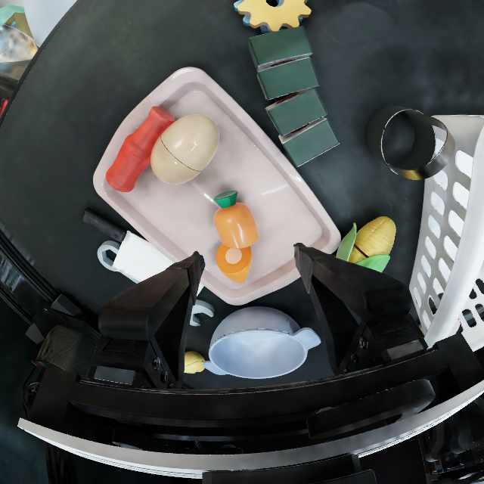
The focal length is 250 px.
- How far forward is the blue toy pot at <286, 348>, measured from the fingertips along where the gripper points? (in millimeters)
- 53 millimetres
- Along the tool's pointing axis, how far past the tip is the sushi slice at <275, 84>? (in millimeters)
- 46 millimetres
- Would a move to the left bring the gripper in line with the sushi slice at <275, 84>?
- no
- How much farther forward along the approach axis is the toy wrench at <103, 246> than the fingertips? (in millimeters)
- 85 millimetres
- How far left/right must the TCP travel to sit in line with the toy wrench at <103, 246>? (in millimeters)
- 155 millimetres left
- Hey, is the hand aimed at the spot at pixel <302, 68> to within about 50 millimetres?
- no
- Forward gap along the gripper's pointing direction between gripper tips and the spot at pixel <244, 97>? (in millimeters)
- 84 millimetres
